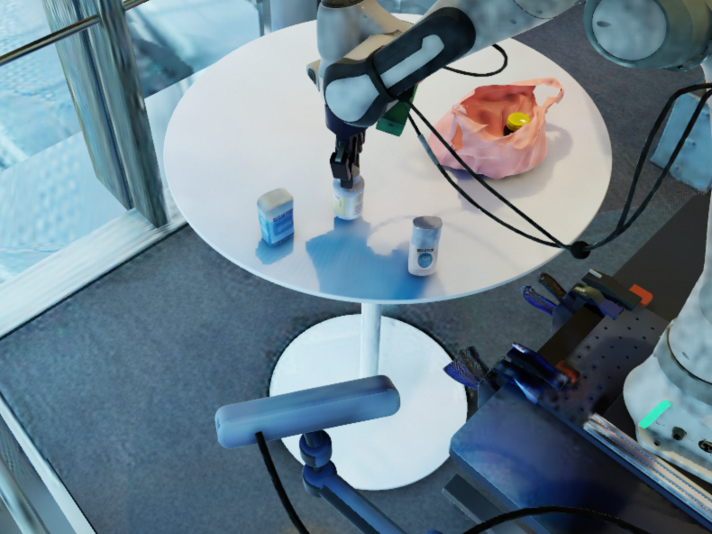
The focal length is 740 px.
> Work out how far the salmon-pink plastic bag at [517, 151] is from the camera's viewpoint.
Around 4.5 feet.
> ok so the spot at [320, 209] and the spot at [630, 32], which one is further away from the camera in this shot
The spot at [320, 209].
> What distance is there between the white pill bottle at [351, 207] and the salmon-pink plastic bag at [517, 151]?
Around 1.1 feet.
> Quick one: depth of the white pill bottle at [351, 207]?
Around 4.3 feet.
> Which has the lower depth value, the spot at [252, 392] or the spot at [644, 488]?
The spot at [644, 488].
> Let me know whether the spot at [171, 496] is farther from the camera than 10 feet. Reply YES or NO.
NO.
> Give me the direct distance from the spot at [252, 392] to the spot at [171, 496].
Around 1.3 feet.
